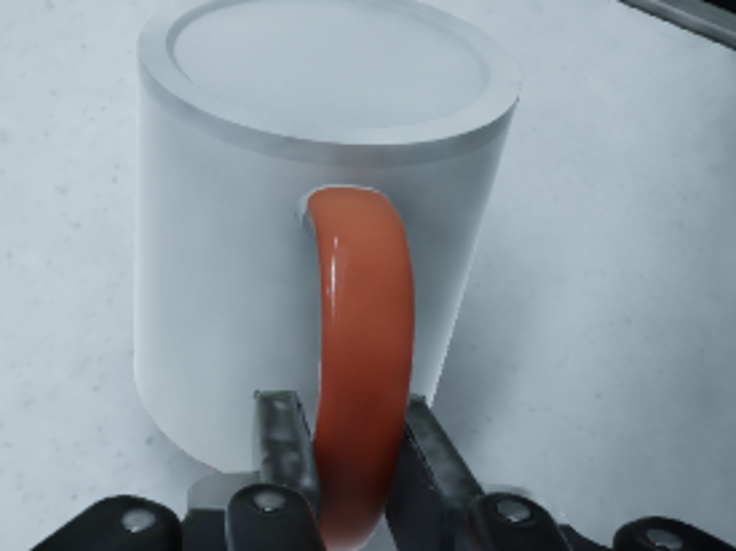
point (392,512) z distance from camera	16 centimeters
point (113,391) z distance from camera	26 centimeters
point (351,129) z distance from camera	16 centimeters
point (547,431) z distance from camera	28 centimeters
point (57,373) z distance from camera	25 centimeters
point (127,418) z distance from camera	25 centimeters
